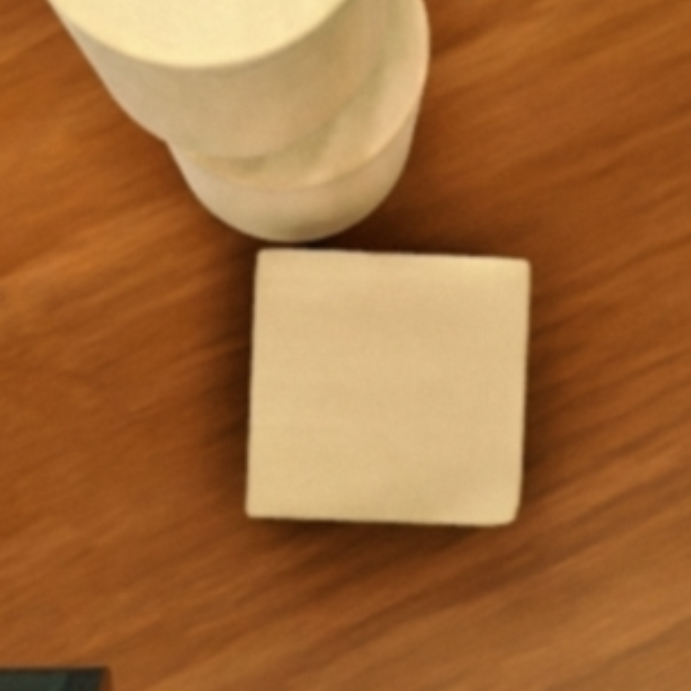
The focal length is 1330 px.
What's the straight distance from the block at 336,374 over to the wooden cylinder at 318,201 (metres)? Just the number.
0.019
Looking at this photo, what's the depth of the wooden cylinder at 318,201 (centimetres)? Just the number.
13.8
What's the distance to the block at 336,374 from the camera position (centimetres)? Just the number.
14.4
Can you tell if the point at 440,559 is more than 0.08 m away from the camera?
yes
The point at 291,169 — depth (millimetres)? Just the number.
130
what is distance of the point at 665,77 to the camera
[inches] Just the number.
6.4
